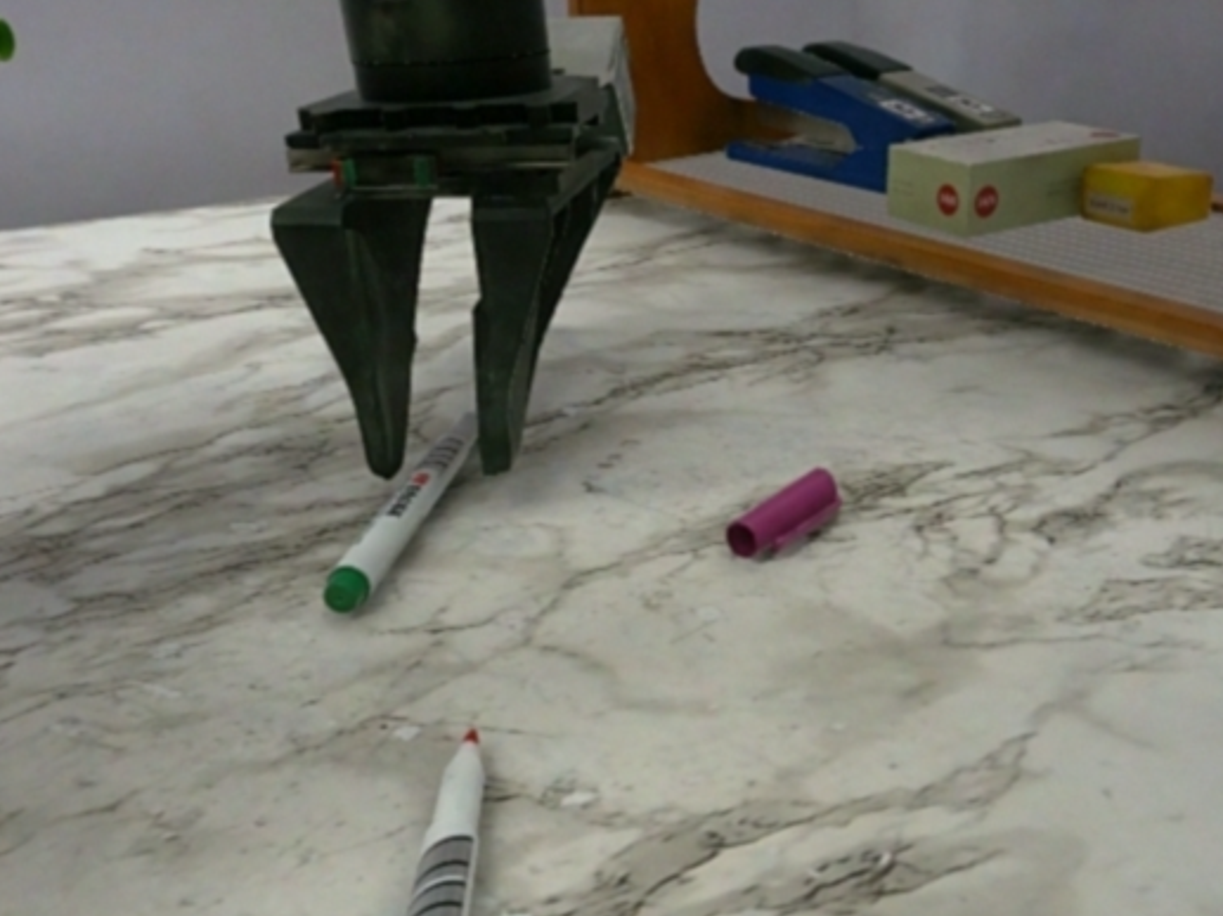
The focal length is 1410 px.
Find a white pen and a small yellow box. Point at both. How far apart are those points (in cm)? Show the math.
White pen: pixel (358, 583), depth ≈ 35.2 cm
Small yellow box: pixel (1120, 195), depth ≈ 62.4 cm
Gap in the image plane ≈ 31.0 cm
Depth gap = 62.4 - 35.2 = 27.2 cm
Total distance = sqrt(gap in the image plane^2 + depth gap^2) = sqrt(31.0^2 + 27.2^2) = 41.2 cm
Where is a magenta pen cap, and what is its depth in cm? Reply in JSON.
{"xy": [781, 517], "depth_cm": 38.2}
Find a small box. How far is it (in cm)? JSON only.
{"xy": [1001, 183], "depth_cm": 61.9}
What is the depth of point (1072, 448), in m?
0.447
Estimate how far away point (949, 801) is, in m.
0.282
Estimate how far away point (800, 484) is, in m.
0.395
